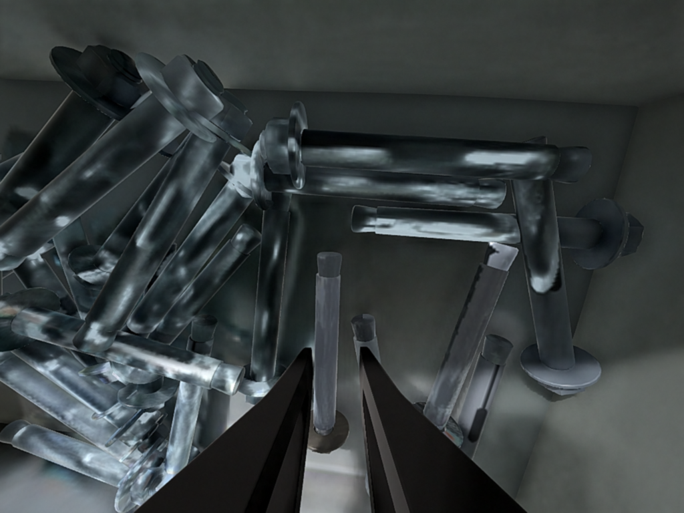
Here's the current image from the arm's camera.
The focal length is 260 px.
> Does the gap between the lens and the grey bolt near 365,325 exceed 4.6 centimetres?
yep
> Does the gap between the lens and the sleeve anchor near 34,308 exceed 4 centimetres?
yep
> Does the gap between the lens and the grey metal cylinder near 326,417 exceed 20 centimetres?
nope
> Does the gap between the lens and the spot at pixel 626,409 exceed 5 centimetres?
yep
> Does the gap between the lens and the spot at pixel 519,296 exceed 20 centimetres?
nope
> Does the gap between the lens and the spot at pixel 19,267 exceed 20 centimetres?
nope
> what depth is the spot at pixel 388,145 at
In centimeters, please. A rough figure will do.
7 centimetres.
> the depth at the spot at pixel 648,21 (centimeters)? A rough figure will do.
Depth: 5 centimetres.
